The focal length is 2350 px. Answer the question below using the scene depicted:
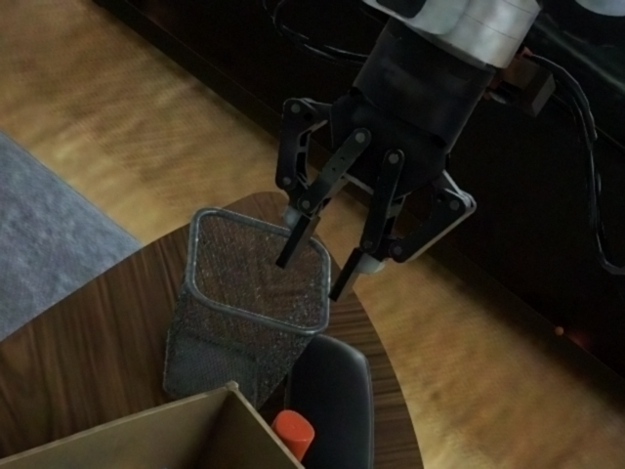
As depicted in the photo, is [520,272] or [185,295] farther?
[520,272]

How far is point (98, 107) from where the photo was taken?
10.818 feet

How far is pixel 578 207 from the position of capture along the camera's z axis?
3.193m

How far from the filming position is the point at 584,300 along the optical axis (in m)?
3.252

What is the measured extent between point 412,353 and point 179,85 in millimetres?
544

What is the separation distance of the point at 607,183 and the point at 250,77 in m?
0.556

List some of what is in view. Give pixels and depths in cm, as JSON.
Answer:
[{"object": "mesh bin", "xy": [204, 354], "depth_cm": 157.8}]

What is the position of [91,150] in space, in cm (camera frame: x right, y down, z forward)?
(-30.4, -11.5, 322.5)

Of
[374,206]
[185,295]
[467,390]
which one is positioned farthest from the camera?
[467,390]

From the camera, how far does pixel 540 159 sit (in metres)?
3.192

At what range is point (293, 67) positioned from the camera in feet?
10.931

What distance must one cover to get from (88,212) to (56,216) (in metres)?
0.044

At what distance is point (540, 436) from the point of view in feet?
10.445

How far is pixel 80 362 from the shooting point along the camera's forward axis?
5.291 ft

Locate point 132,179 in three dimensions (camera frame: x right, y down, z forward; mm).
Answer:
(-247, -76, 3218)

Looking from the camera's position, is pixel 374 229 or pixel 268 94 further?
pixel 268 94

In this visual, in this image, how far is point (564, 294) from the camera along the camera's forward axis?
3264 mm

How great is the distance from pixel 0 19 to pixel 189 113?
30.1cm
